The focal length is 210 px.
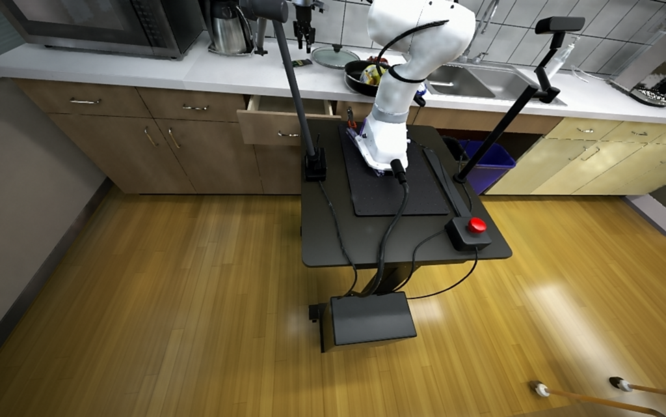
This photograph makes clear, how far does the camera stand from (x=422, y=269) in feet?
4.742

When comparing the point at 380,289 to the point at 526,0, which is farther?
the point at 526,0

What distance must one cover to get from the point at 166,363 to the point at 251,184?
1013mm

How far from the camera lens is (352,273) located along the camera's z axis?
136.9 cm

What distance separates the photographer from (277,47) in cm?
122.0

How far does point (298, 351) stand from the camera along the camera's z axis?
3.583 feet

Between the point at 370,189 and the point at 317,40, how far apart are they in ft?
3.909

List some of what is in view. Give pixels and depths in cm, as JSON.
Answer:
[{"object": "low door", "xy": [120, 149], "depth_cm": 114.1}, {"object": "glass pan lid", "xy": [334, 60], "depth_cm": 113.2}]

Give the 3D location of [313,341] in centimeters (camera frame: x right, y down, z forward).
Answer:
(-10.1, 69.4, 112.7)

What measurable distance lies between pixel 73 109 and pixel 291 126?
97.9 cm

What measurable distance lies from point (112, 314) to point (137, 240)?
1.408 ft

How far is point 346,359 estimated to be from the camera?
109.6cm

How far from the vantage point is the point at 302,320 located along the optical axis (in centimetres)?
117.6

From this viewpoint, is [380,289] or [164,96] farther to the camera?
[164,96]

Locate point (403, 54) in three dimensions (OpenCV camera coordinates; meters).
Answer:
(0.456, -0.993, 1.388)

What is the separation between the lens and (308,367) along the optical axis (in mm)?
1059

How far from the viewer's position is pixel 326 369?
106.3 centimetres

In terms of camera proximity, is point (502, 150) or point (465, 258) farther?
point (502, 150)
